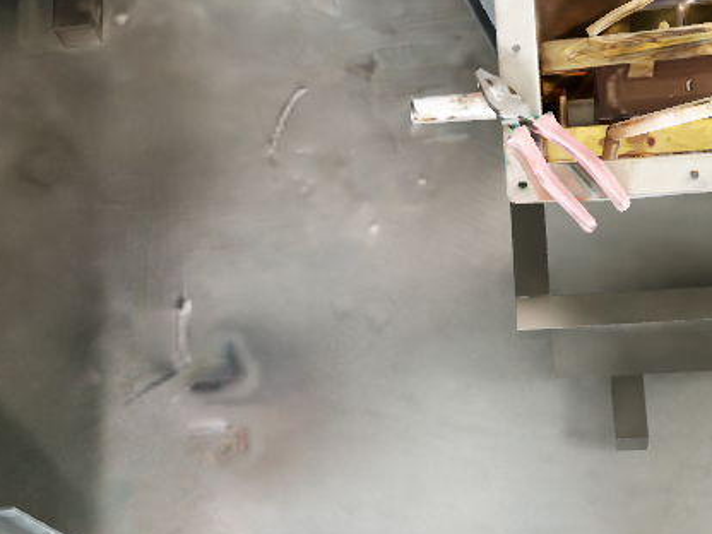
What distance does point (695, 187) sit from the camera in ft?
4.668

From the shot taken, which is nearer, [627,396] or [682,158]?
[682,158]

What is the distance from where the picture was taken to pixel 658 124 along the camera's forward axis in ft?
4.545

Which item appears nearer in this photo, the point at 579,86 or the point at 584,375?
the point at 579,86

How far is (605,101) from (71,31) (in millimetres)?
1309

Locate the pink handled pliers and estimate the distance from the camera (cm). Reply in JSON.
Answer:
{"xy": [510, 115], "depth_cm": 146.3}

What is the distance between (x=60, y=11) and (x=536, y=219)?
116.7cm

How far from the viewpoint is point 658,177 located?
1432 millimetres

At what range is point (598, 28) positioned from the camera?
1592mm

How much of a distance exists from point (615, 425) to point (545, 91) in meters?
0.667

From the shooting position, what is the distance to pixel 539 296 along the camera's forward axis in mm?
1821

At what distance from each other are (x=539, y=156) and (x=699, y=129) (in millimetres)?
254

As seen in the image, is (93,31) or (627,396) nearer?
(627,396)

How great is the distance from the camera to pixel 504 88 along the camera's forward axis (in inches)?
58.20

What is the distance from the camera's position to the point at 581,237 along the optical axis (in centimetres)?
163.7

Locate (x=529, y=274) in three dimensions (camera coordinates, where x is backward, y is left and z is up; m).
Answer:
(-1.835, -0.236, -0.010)

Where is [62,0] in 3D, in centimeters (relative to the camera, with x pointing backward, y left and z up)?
(-259.0, 56.5, 51.2)

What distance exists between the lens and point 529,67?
1494 millimetres
